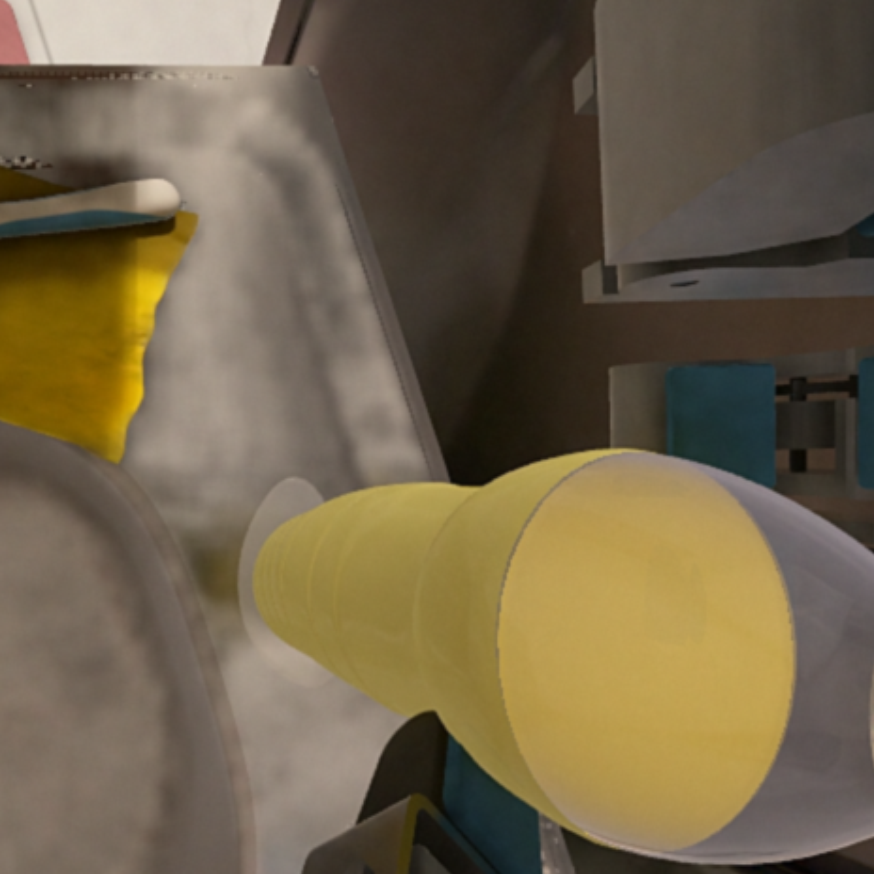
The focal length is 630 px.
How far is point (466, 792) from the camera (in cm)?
9.3
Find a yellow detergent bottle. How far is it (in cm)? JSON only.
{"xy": [731, 675], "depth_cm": 6.5}
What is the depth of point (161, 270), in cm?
27.6
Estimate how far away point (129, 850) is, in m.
0.357
